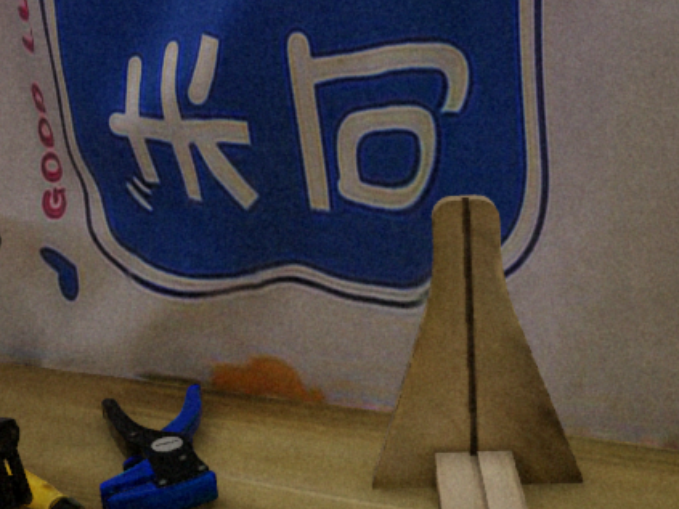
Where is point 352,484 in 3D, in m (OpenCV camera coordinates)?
(0.009, 0.151, 0.560)

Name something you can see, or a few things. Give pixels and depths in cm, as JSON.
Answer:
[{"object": "light wooden stand", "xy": [459, 421], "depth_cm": 53.4}]

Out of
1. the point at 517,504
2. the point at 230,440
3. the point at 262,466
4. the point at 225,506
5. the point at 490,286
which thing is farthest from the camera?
the point at 230,440

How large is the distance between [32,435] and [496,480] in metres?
0.365

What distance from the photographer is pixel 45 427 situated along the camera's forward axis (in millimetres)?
678

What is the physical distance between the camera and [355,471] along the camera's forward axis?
57.6 cm

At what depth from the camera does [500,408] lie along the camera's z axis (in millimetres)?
530

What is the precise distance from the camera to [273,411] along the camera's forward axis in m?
0.676

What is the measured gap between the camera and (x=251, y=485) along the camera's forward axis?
568 mm

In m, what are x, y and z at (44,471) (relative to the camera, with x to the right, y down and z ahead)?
(-0.205, 0.151, 0.609)

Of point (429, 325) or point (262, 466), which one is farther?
point (262, 466)

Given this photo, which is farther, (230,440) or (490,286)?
(230,440)

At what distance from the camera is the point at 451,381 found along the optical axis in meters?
0.528

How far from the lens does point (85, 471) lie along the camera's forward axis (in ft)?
1.984

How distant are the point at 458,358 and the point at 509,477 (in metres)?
0.077

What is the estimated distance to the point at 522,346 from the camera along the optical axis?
0.518 m

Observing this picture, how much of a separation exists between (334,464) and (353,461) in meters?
0.014

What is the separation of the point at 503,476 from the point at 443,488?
3.8cm
